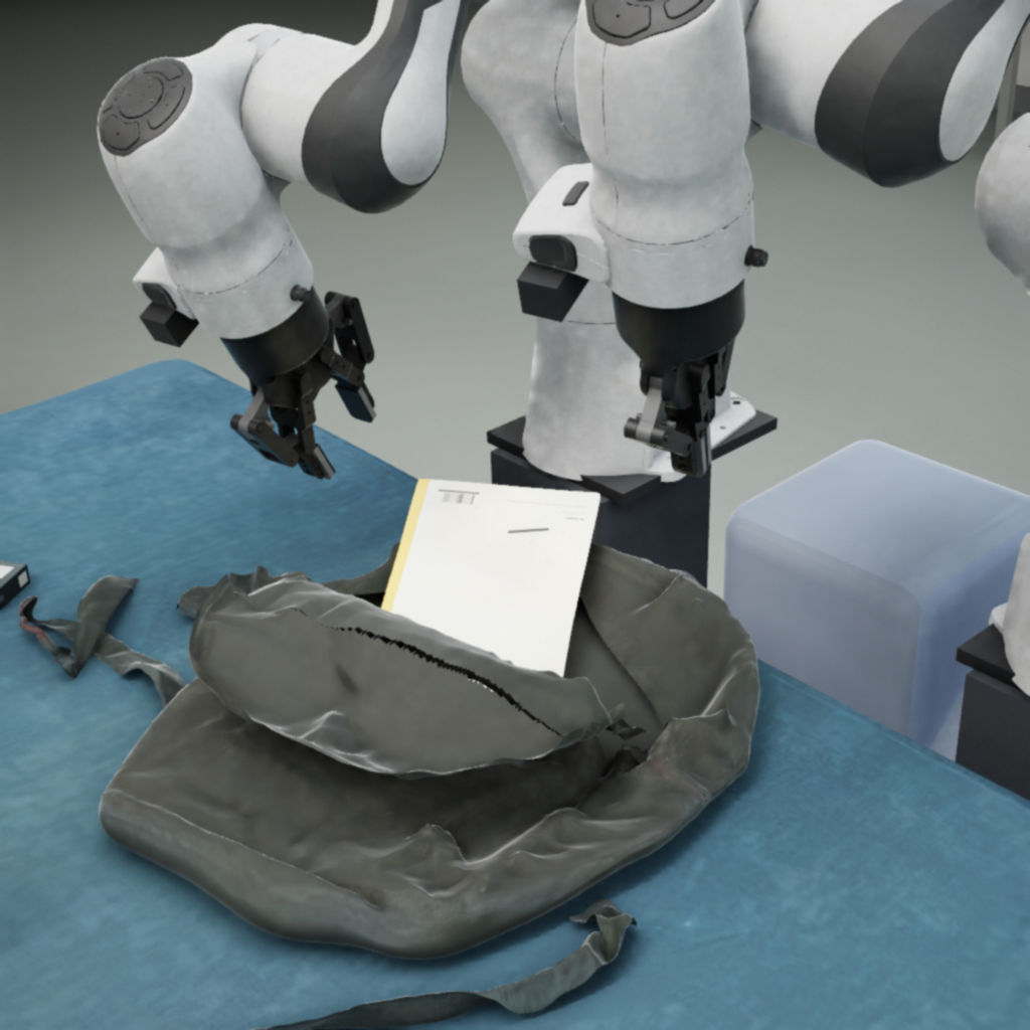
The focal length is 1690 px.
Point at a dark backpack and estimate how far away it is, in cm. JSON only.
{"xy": [308, 707], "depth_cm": 105.4}
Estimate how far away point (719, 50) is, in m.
0.809
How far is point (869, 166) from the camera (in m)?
0.845
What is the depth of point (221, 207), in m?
1.069
